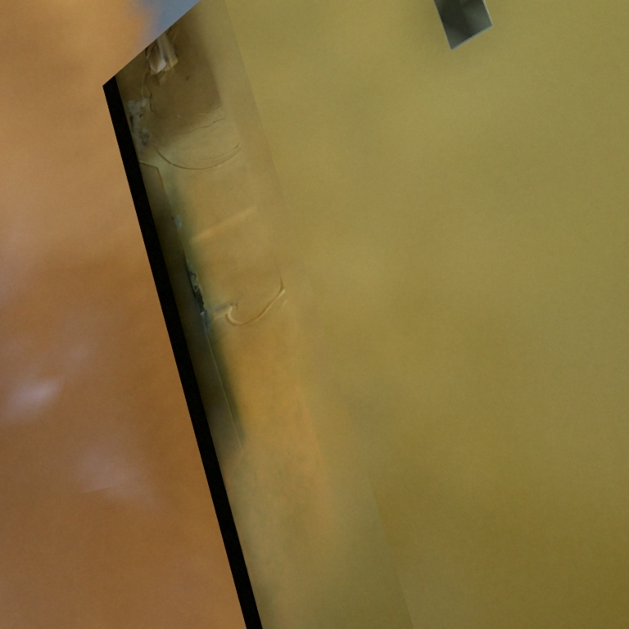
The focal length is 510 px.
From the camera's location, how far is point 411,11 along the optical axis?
1.486 metres

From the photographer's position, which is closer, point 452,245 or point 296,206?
point 452,245

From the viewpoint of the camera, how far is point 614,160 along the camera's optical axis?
49.18 inches

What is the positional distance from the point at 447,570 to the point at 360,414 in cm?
51.8

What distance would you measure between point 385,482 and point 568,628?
59.8cm

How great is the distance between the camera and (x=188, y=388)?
201.9 cm

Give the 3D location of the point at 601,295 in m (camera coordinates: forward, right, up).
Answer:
(1.278, 0.714, 0.048)

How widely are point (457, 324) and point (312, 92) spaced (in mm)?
879

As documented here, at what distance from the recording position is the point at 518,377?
1.388 m

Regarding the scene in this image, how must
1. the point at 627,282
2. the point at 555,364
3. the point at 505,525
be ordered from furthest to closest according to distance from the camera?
the point at 505,525 > the point at 555,364 > the point at 627,282

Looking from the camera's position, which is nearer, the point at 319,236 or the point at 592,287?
the point at 592,287

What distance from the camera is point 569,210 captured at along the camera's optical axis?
130.5 centimetres

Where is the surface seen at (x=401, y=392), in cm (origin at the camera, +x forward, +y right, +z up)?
(156.4, 26.6, -23.8)

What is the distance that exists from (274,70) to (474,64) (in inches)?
26.64

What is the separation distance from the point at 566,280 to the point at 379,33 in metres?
0.905

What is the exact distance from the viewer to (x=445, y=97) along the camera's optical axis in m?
1.449

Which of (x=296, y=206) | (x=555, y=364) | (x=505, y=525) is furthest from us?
(x=296, y=206)

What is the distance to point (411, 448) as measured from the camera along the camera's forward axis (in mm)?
1557

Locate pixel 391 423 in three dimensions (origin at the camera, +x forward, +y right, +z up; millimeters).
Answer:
(1587, 237, -335)

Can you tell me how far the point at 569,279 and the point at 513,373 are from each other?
28.7cm

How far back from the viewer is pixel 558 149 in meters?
1.311

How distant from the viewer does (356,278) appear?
1621 mm

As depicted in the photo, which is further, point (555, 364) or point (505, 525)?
point (505, 525)
